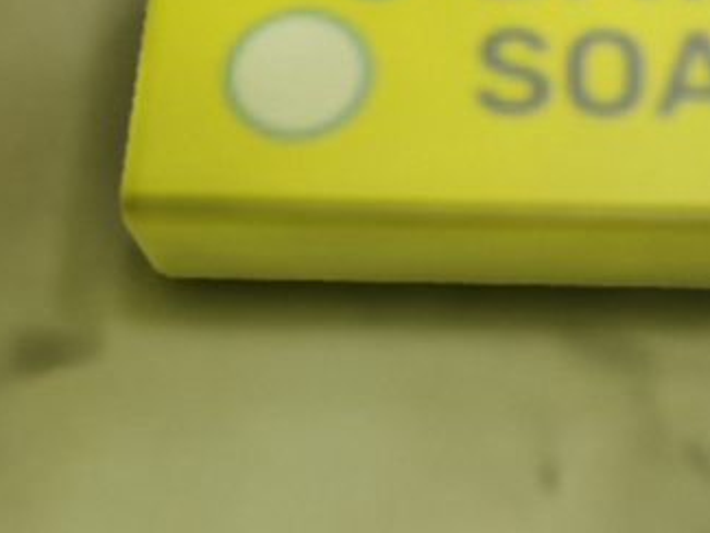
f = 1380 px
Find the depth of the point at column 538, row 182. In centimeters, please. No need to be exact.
11 cm
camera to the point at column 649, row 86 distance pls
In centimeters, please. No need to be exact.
12 cm
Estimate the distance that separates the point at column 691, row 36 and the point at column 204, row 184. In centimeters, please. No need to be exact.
4 cm
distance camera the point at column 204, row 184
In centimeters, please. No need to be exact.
12 cm
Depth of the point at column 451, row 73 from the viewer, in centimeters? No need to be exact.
12 cm
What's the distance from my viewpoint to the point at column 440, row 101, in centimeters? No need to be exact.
12 cm
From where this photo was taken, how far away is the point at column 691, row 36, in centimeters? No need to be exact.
12 cm
